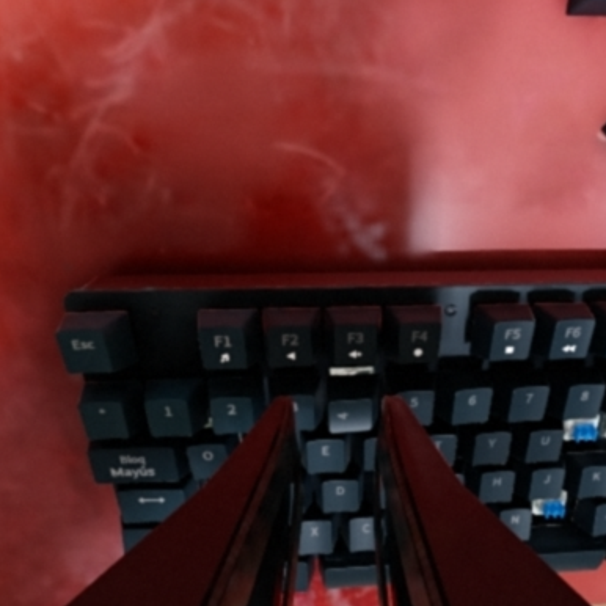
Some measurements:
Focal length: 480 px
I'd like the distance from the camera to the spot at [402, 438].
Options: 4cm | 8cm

8cm

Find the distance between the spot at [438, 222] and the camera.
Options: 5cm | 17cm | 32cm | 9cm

17cm

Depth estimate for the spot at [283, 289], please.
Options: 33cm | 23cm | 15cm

15cm

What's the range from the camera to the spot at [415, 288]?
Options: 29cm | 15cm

15cm

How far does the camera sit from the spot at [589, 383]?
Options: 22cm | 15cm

15cm

